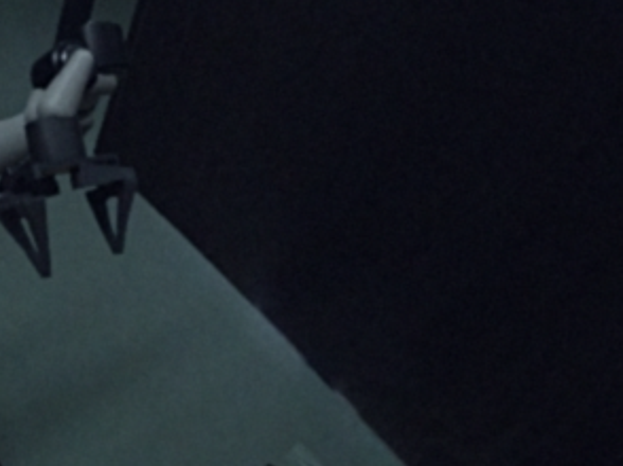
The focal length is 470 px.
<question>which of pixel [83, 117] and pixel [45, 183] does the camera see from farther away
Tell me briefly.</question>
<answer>Pixel [83, 117], by depth.</answer>
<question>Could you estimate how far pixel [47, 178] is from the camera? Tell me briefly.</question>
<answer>Looks like 40.2cm.</answer>
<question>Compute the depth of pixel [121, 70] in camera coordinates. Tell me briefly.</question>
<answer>Roughly 46.3cm from the viewpoint.</answer>
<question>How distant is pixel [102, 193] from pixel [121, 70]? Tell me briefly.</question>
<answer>Roughly 14.0cm in a straight line.</answer>
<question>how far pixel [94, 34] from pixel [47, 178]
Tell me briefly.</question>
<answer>About 16.4cm, straight-line.</answer>
